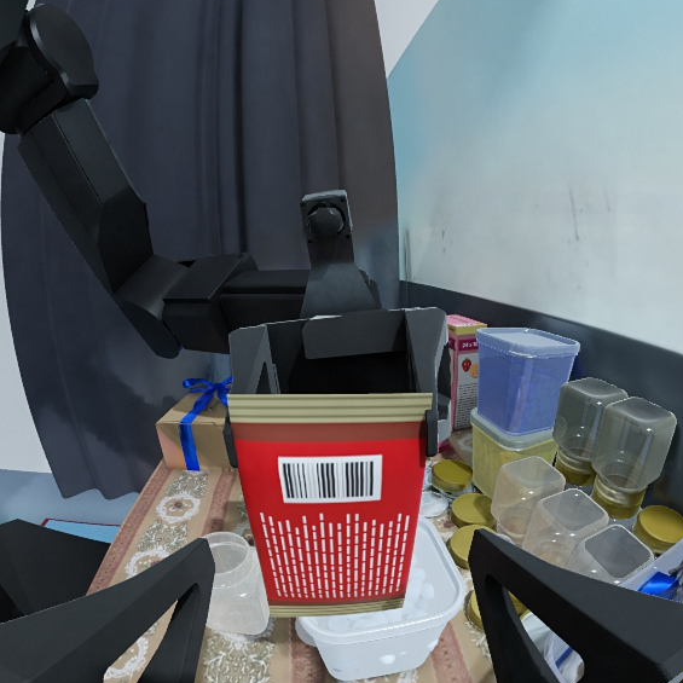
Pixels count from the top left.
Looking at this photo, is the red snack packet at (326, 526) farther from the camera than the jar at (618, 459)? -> no
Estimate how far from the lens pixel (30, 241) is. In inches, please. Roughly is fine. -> Close to 29 in.
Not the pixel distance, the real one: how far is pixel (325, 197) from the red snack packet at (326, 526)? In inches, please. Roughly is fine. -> About 6 in, straight-line.
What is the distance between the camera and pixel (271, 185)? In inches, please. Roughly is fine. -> It's about 31 in away.
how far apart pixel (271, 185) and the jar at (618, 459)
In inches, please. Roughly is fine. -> It's about 34 in.
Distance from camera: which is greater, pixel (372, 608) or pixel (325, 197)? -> Pixel (325, 197), by depth.
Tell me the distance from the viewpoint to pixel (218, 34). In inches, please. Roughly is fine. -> Roughly 27 in.
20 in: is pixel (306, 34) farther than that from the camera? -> yes
